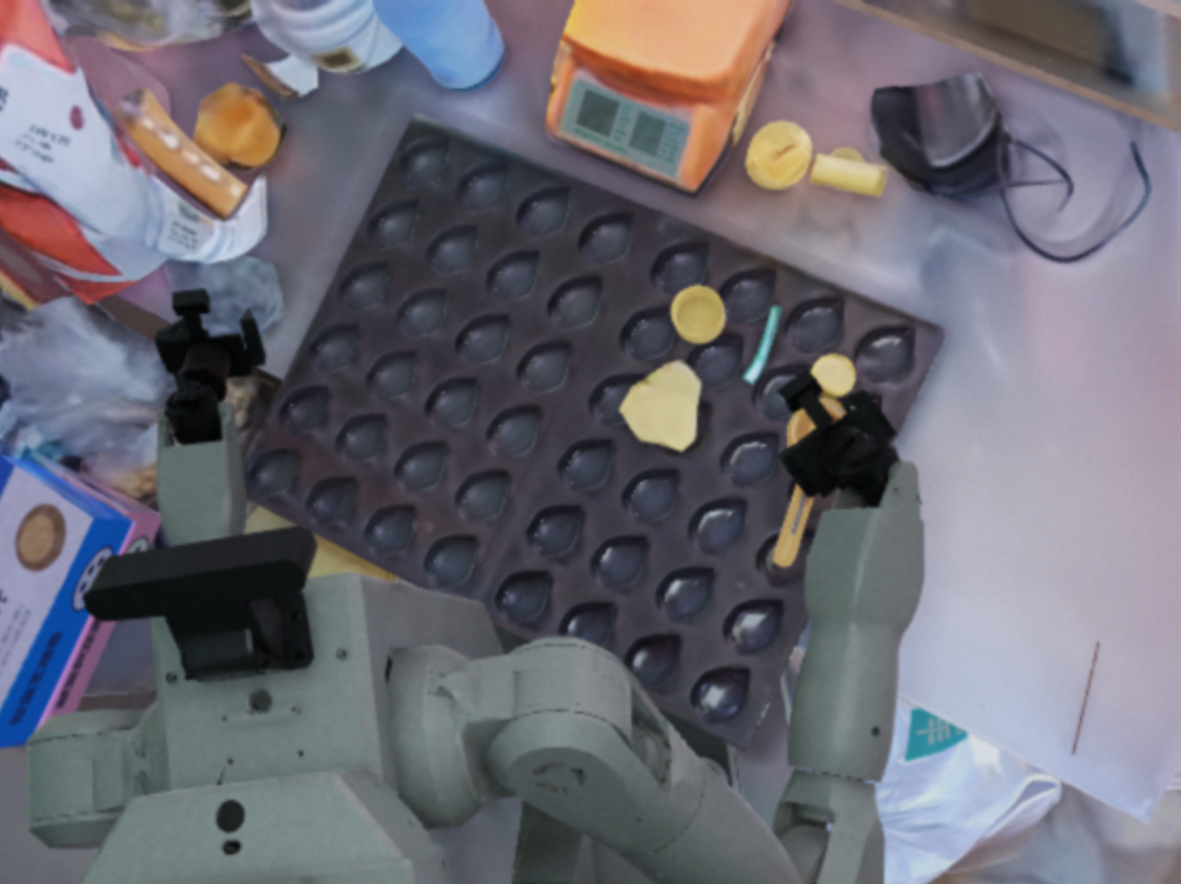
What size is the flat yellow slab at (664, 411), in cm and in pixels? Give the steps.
True size ~ 11.3 cm
Edges: (638, 439), (698, 378)
Size in the image = sqrt((698 - 638)**2 + (439 - 378)**2) = 86 px
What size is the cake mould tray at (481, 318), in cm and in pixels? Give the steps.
True size ~ 59.9 cm
Edges: (345, 549), (534, 162)
Size in the image = sqrt((534 - 345)**2 + (549 - 162)**2) = 431 px
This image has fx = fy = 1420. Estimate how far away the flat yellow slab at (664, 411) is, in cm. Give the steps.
Depth = focal length * true size / size in the image = 1420 * 11.3 / 86 = 186.6 cm
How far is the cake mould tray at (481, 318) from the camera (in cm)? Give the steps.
Depth = focal length * true size / size in the image = 1420 * 59.9 / 431 = 197.4 cm
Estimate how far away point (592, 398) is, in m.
1.92
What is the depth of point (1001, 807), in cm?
200.5
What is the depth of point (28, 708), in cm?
224.3
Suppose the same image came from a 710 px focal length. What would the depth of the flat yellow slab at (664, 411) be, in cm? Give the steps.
Depth = focal length * true size / size in the image = 710 * 11.3 / 86 = 93.3 cm
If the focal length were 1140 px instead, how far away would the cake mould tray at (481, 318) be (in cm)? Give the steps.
Depth = focal length * true size / size in the image = 1140 * 59.9 / 431 = 158.4 cm
